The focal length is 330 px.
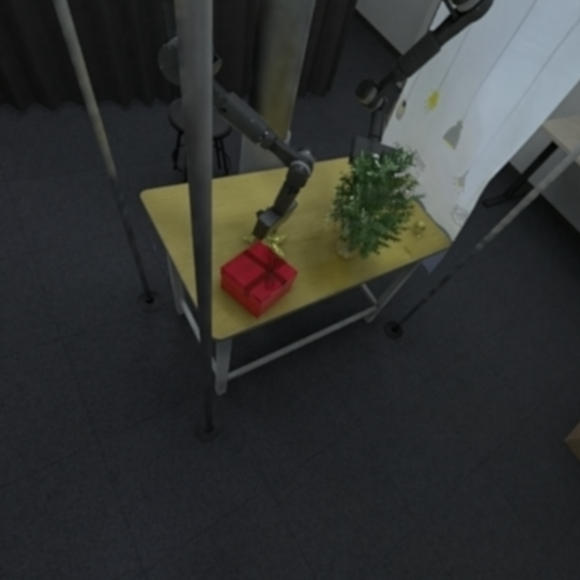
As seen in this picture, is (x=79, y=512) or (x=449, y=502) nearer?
(x=79, y=512)

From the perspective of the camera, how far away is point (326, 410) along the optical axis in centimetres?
161.6

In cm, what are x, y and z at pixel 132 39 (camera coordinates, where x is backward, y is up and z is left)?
(-223.1, 148.0, 90.8)

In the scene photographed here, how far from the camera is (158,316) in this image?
1735 millimetres

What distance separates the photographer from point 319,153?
2.726m

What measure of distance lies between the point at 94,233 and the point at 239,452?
1.357 metres

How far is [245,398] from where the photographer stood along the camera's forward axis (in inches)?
62.35

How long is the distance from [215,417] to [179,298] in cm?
56.9

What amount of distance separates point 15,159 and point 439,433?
2.742m

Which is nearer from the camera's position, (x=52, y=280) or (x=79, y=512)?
(x=79, y=512)

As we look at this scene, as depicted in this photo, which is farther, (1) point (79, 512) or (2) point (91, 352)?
(2) point (91, 352)

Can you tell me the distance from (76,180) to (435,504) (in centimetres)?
256.1

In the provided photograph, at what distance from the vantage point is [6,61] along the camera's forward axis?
2079 mm

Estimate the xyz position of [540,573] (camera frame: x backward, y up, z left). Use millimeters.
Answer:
(-1359, -1338, -1188)

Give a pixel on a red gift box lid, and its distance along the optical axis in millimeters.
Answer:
[268, 276], 939 millimeters

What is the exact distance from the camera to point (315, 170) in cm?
141.0

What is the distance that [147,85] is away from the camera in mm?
2432

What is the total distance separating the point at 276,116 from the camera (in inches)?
48.09
